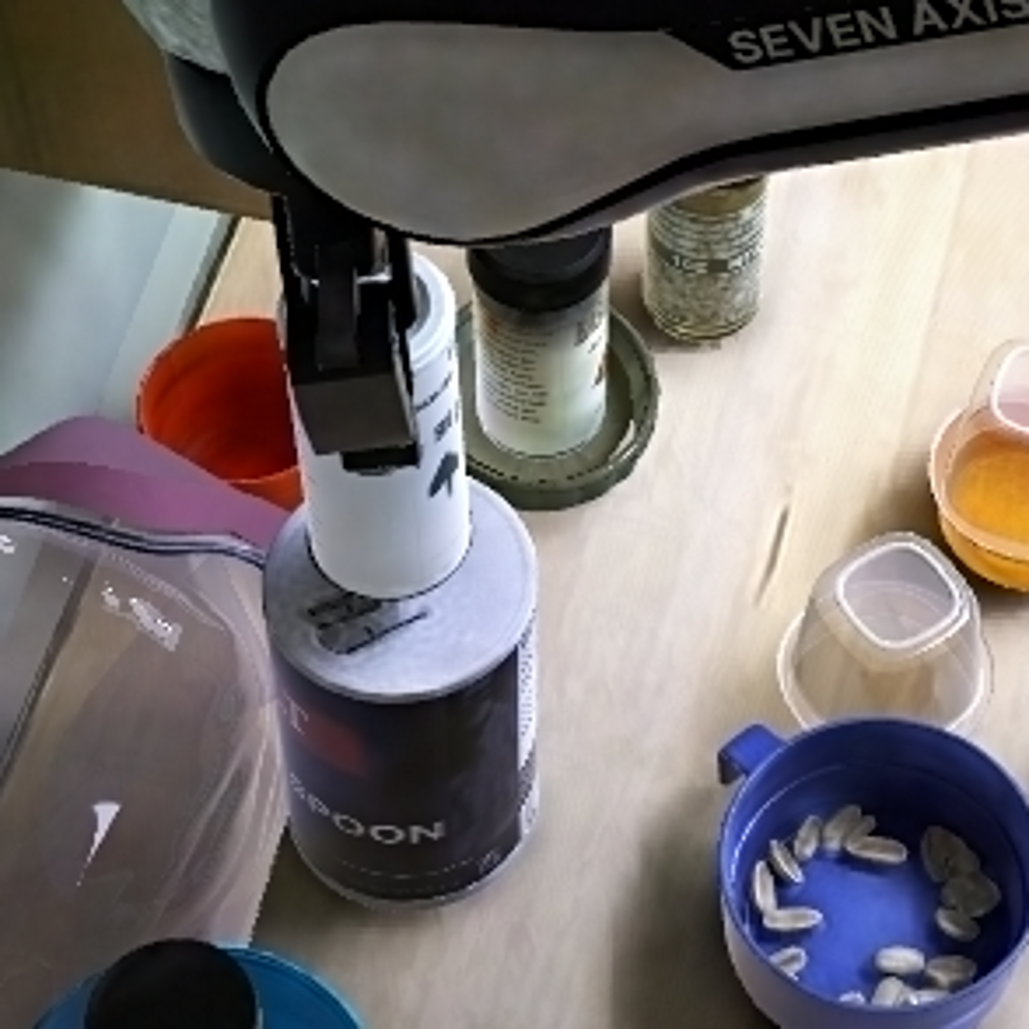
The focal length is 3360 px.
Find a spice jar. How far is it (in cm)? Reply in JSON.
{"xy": [701, 243], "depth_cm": 121.9}
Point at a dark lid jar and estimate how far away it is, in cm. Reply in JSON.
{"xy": [558, 386], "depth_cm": 117.9}
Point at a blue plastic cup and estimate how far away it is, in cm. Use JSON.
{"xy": [985, 813], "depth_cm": 112.3}
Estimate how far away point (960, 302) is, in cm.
128.9
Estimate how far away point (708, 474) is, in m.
1.232
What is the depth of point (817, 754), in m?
1.120
